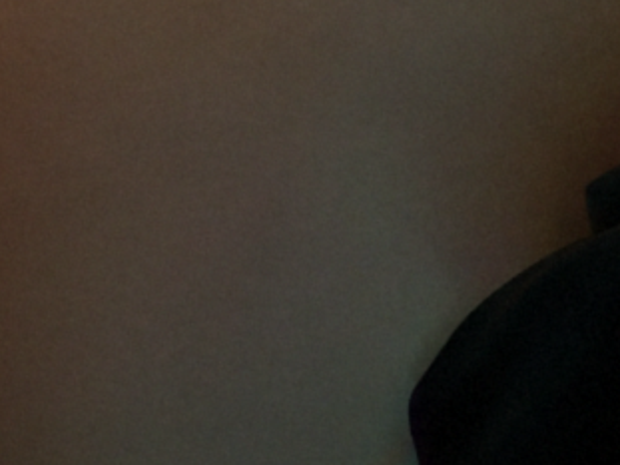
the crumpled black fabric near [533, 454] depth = 63.0 centimeters.
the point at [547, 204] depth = 80.7 centimeters.
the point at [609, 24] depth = 89.0 centimeters.
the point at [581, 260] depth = 67.6 centimeters.
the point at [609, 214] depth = 74.2 centimeters.
